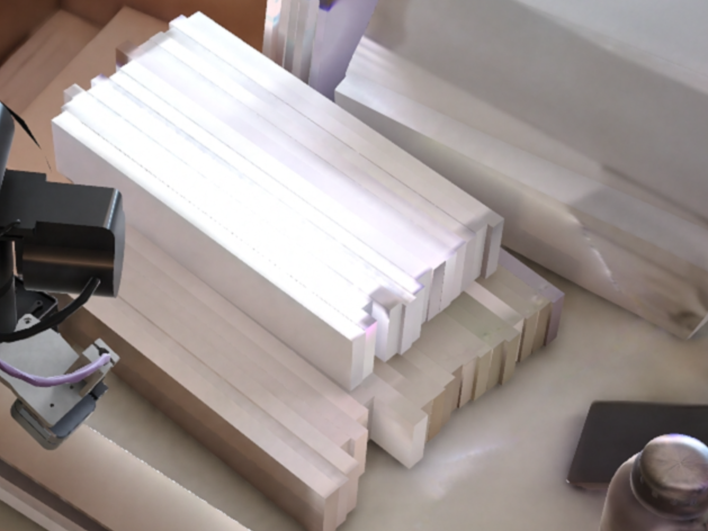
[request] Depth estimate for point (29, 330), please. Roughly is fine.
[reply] It's about 1.3 m away.
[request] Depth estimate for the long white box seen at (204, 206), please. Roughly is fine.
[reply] It's about 1.5 m away.
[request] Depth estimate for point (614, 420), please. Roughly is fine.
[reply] It's about 1.5 m away.
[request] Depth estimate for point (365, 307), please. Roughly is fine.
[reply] It's about 1.5 m away.
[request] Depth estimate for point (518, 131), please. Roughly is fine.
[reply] It's about 1.6 m away.
